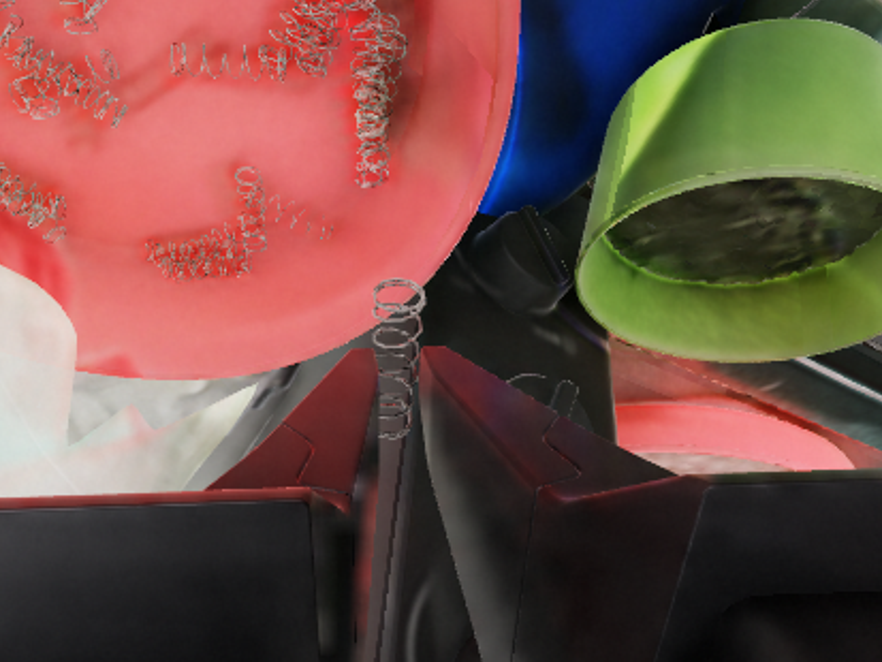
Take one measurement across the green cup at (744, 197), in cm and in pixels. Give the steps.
True size ≈ 12.4 cm
Edge pixels: (698, 38), (791, 358)
Apparent size = √((791 - 698)² + (358 - 38)²) = 333 px
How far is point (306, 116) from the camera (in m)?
0.190
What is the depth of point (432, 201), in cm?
17.3
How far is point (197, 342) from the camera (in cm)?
23.3
